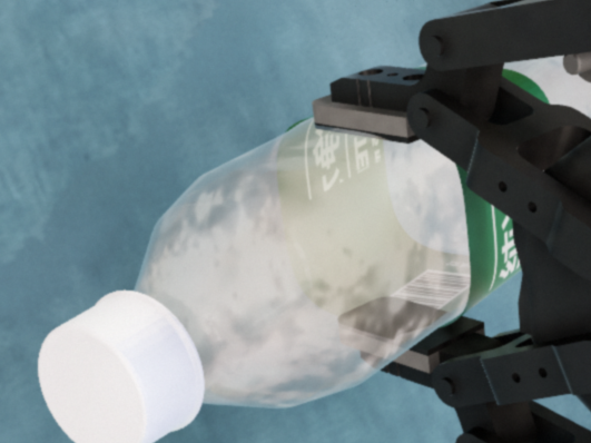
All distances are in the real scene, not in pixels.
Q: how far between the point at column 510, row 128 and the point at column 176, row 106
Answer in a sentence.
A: The straight-line distance between the point at column 510, row 128 and the point at column 176, row 106 is 156 mm.
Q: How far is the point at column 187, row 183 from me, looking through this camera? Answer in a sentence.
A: The point at column 187, row 183 appears at a camera distance of 450 mm.
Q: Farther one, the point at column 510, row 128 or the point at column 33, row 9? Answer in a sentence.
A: Between the point at column 510, row 128 and the point at column 33, row 9, the one lying at greater depth is the point at column 33, row 9.
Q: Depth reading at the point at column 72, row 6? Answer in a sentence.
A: The distance from the camera to the point at column 72, row 6 is 435 mm.
